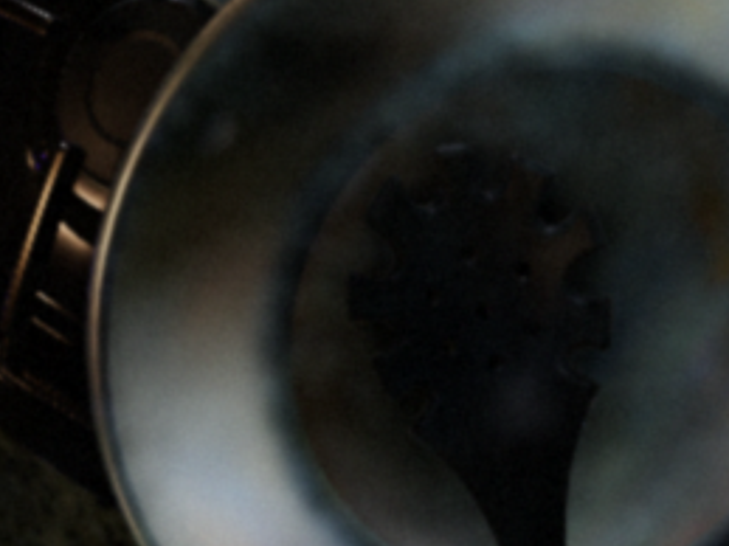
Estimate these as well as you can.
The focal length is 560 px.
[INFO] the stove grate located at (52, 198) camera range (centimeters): 18
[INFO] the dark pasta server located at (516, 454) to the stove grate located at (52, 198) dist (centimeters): 17
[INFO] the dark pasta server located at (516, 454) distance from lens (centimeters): 13
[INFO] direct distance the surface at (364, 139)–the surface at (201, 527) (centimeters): 12
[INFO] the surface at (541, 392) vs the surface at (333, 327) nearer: surface at (541, 392)
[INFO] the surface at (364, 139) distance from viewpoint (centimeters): 16
